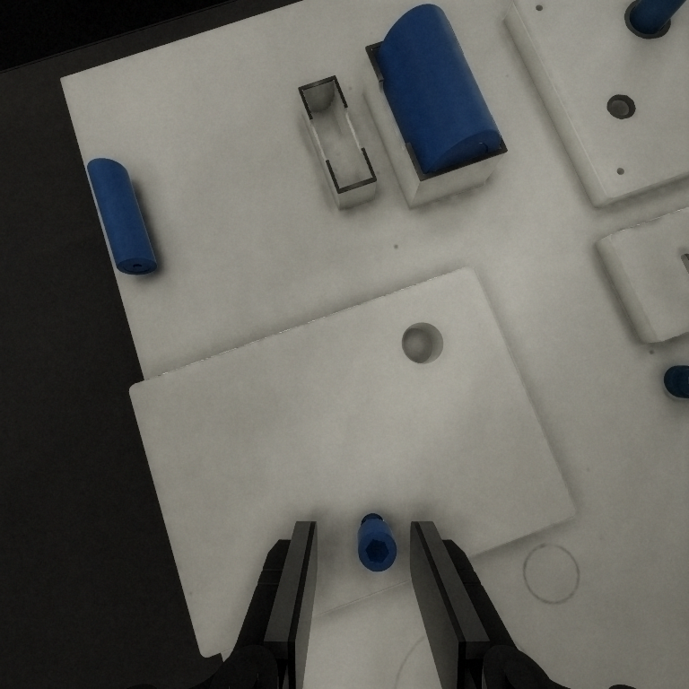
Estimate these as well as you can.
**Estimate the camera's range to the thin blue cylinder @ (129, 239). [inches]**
roughly 4.6 inches

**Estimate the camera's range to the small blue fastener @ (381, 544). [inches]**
roughly 3.7 inches

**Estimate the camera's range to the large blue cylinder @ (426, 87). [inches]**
roughly 4.1 inches

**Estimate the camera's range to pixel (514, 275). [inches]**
roughly 5.0 inches

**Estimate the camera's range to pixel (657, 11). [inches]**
roughly 4.8 inches

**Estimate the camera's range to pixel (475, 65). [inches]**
roughly 5.4 inches

